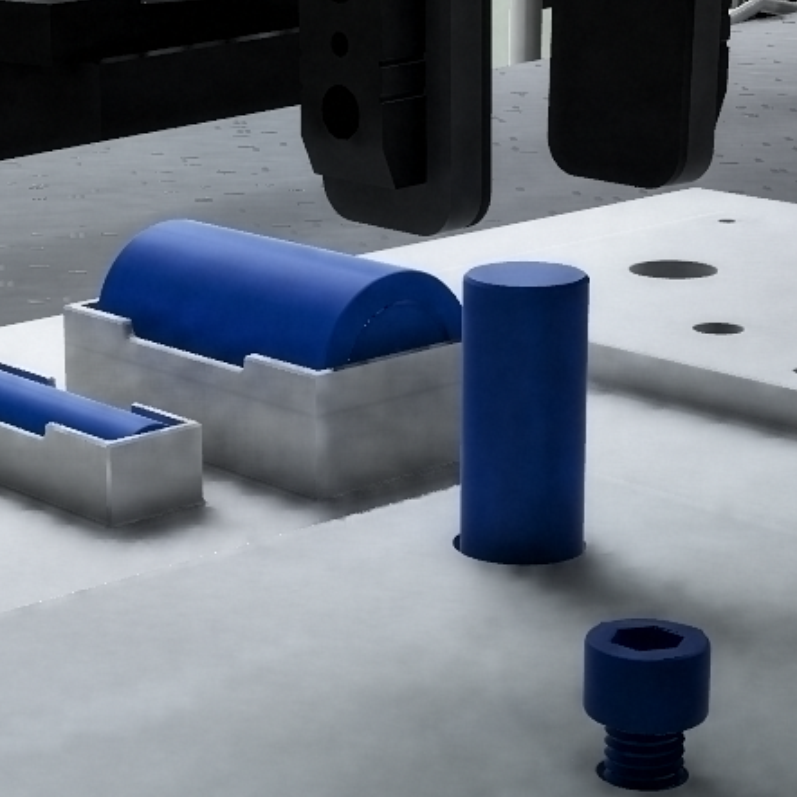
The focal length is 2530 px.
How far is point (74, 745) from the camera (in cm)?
26.9
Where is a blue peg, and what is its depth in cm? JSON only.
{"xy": [523, 345], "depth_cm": 31.4}
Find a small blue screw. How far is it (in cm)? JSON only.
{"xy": [662, 668], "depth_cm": 24.8}
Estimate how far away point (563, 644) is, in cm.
29.2
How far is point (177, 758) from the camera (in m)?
0.265
